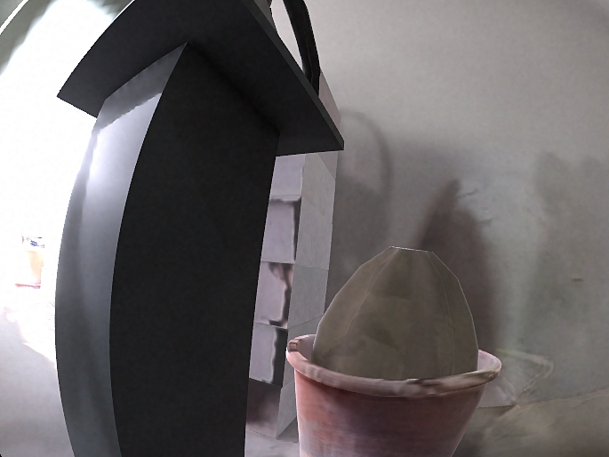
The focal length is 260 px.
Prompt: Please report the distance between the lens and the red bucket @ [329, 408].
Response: ~203 mm.

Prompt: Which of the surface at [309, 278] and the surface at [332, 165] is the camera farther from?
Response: The surface at [332, 165].

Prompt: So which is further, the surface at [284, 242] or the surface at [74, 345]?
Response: The surface at [284, 242].

